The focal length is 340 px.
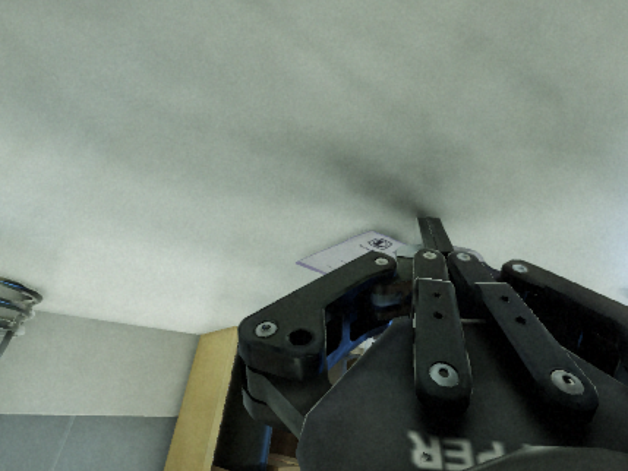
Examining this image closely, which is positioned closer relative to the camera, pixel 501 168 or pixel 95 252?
pixel 501 168

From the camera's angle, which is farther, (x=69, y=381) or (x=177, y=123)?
(x=69, y=381)

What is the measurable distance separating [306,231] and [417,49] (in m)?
0.123

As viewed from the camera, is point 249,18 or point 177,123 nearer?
point 249,18

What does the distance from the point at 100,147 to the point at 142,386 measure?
1.492 feet

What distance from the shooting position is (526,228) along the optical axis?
0.159m

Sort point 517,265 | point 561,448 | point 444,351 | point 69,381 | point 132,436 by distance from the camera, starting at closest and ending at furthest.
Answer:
1. point 561,448
2. point 444,351
3. point 517,265
4. point 69,381
5. point 132,436

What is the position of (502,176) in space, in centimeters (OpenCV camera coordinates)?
(7.6, -2.4, 12.3)

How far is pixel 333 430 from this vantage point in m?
0.071

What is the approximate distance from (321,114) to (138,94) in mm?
57

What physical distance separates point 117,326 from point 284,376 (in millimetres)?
493

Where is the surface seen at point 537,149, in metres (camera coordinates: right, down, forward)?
(0.080, -0.031, 0.106)

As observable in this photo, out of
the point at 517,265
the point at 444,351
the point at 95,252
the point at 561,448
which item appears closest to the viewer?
the point at 561,448

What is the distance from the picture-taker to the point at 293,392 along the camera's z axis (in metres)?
0.086

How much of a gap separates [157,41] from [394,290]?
0.340 feet

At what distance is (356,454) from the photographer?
0.067m

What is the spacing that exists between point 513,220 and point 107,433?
1.782 feet

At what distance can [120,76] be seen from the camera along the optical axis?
0.339 ft

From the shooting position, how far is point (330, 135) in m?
0.114

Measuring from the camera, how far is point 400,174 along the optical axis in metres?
0.130

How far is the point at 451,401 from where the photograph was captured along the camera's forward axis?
6.7 cm

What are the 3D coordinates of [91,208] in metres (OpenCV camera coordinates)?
(-0.111, -0.017, 0.190)

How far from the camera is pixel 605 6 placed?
6.1 cm
